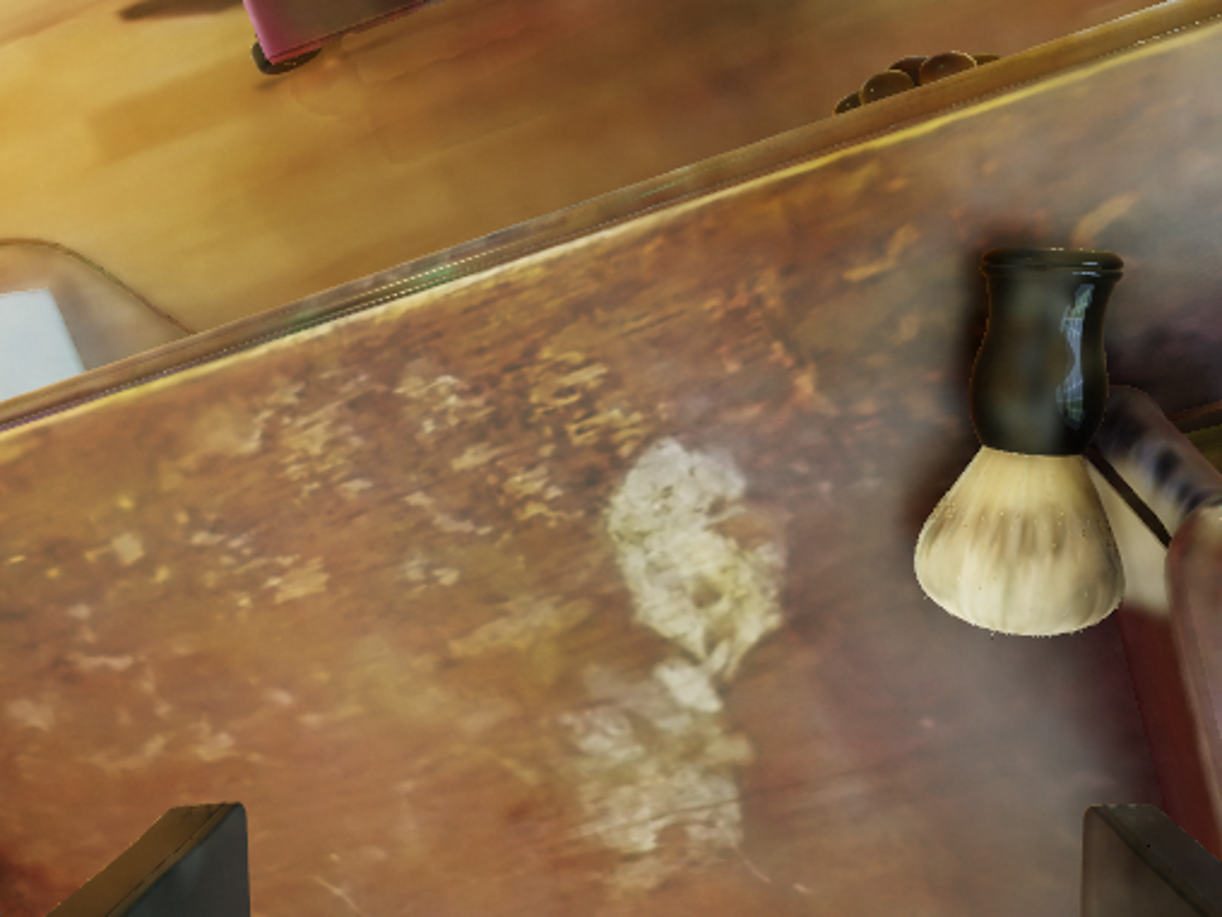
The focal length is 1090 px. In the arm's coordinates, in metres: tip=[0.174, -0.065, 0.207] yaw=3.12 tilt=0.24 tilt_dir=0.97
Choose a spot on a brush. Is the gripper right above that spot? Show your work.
Brush: at (1025, 571)
Spot straight below the gripper: (761, 424)
Error right in the picture ≈ 0.072 m
Error up in the picture ≈ -0.024 m
Picture right, in the arm's axes = (cos(yaw), sin(yaw)) = (cos(3.12), sin(3.12)) = (-1.000, 0.022)
Picture up, in the arm's axes = (-sin(yaw), cos(yaw)) = (-0.022, -1.000)
Move = error right · picture right + error up · picture up = 0.072 · (-1.000, 0.022) + (-0.024) · (-0.022, -1.000) = (-0.071, 0.026) m
Target = tip + move = (0.174, -0.065) + (-0.071, 0.026) = (0.103, -0.039) m
Length of the move = √((-0.071)² + 0.026²) = 0.076 m
Lined up (within 0.02 m)? 0.076 ≥ 0.02, so no
